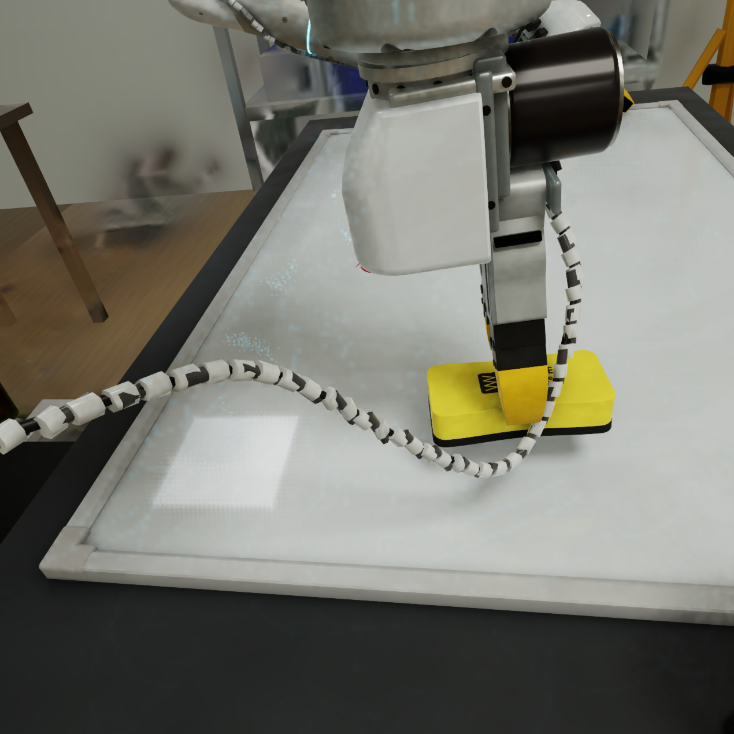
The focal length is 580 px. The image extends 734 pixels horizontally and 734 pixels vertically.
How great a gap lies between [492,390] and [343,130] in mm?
822

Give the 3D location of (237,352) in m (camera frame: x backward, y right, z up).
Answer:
(-0.539, -0.120, 0.013)

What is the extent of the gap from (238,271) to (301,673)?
0.453m

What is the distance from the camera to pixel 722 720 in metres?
0.270

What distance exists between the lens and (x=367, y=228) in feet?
0.867

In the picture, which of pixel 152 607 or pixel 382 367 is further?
pixel 382 367

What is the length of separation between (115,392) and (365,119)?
0.149 metres

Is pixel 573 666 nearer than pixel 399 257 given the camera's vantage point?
No

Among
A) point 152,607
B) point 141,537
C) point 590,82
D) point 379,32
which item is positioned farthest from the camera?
point 141,537

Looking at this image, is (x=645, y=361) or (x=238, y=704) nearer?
(x=238, y=704)

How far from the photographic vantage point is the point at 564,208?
0.695m

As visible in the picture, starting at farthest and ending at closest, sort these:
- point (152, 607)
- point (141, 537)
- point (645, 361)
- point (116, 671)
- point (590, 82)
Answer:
1. point (645, 361)
2. point (141, 537)
3. point (152, 607)
4. point (116, 671)
5. point (590, 82)

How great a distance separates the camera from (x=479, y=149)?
0.779ft

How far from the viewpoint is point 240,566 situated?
35.2cm

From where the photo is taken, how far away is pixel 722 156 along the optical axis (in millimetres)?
748

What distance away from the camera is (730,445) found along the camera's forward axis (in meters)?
0.384

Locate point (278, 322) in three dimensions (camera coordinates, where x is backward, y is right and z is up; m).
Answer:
(-0.572, -0.086, 0.043)

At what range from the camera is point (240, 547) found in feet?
1.207

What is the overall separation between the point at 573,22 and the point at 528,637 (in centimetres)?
84.6

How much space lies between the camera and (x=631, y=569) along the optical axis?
0.325 meters

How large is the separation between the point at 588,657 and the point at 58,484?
383 millimetres

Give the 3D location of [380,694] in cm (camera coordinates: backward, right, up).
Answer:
(-29.8, 0.7, -16.7)

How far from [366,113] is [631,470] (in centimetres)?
27.7
